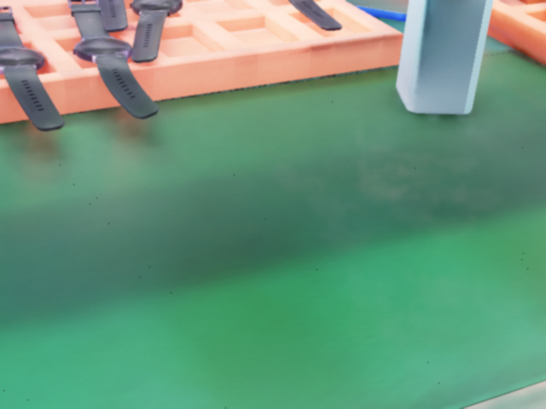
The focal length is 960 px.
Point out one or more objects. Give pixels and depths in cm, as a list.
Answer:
- black watch (324, 18): 85.1 cm
- white bottle (440, 66): 75.0 cm

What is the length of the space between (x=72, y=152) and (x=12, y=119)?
0.066 m

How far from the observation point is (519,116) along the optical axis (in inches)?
30.82

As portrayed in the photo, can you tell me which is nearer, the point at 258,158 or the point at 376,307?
the point at 376,307

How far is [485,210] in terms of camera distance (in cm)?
64.4

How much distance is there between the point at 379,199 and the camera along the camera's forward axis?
645 millimetres

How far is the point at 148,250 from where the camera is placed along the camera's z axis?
0.571 meters

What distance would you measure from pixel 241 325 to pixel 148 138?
0.745 ft

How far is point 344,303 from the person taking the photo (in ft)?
1.769

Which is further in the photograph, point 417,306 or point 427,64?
point 427,64

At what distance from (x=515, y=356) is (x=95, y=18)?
0.471 meters

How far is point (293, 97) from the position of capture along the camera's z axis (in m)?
0.781

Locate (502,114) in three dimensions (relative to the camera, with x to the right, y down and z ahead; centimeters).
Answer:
(18.6, -7.3, 78.3)

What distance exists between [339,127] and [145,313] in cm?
27.8

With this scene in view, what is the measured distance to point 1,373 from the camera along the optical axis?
46.7cm

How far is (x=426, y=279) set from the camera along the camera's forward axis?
56.7 cm

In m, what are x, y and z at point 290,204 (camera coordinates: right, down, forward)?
(0.011, 0.000, 0.631)

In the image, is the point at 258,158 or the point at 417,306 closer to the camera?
the point at 417,306
